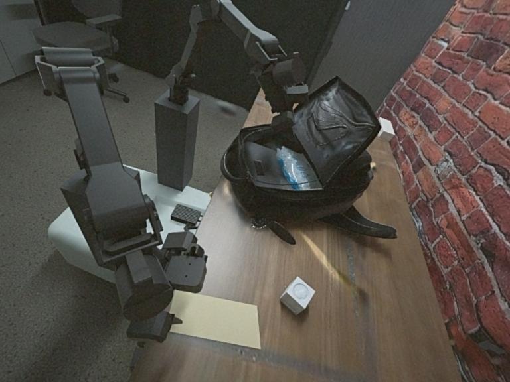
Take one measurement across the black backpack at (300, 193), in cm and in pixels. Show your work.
Actual size ≈ 40.6 cm
Opposite edges: (250, 222), (369, 155)
Apparent size = √((369 − 250)² + (222 − 155)²) = 137 px
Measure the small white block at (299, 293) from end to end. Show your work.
Actual size ≈ 7.2 cm
Opposite edges: (287, 307), (307, 285)
Apparent size = √((307 − 287)² + (307 − 285)²) = 30 px
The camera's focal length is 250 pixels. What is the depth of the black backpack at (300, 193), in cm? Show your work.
Distance from the camera = focal length × actual size ÷ apparent size = 250 × 40.6 ÷ 137 = 74.1 cm
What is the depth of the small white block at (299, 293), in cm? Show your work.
Distance from the camera = focal length × actual size ÷ apparent size = 250 × 7.2 ÷ 30 = 60.0 cm
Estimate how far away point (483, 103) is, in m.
0.840
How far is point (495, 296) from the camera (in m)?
0.569
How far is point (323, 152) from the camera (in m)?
0.736
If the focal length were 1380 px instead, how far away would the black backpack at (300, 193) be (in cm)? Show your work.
Distance from the camera = focal length × actual size ÷ apparent size = 1380 × 40.6 ÷ 137 = 409.0 cm
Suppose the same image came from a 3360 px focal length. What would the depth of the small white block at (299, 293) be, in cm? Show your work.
Distance from the camera = focal length × actual size ÷ apparent size = 3360 × 7.2 ÷ 30 = 806.4 cm
